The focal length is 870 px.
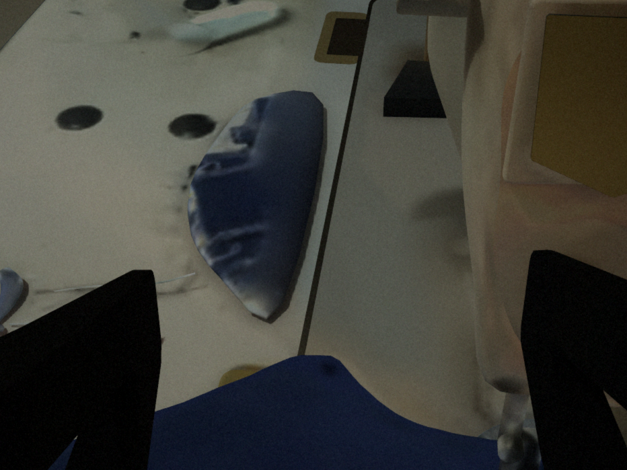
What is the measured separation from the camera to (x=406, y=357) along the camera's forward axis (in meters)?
0.35

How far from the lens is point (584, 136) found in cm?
18.2

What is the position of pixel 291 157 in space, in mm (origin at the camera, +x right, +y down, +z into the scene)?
(-11, -40, 445)

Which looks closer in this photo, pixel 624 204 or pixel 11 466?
pixel 11 466

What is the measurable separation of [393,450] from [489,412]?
0.135ft

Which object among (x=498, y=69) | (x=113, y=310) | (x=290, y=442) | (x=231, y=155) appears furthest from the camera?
(x=231, y=155)

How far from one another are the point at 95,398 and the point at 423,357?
0.28 meters

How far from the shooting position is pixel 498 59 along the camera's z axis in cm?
17.7

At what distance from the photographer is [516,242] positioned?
20.8cm

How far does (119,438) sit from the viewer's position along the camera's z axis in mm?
103

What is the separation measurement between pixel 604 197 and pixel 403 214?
232mm

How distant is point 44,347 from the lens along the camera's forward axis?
7.7 cm

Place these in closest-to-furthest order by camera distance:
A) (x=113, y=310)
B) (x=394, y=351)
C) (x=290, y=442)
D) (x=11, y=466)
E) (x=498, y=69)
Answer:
(x=11, y=466), (x=113, y=310), (x=498, y=69), (x=290, y=442), (x=394, y=351)

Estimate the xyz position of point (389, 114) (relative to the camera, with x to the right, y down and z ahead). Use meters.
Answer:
(0.043, -0.069, 0.496)

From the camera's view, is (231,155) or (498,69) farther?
(231,155)

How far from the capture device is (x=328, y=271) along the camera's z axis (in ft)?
1.29

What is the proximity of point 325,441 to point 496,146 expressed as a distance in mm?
166

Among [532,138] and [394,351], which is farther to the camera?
[394,351]

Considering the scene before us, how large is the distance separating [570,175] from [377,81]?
13.77 inches

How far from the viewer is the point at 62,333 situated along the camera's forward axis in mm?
82

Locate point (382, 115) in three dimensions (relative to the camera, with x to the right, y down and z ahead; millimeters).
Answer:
(40, -68, 497)

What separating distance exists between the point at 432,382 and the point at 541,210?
157mm

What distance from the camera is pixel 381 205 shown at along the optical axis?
1.417 feet
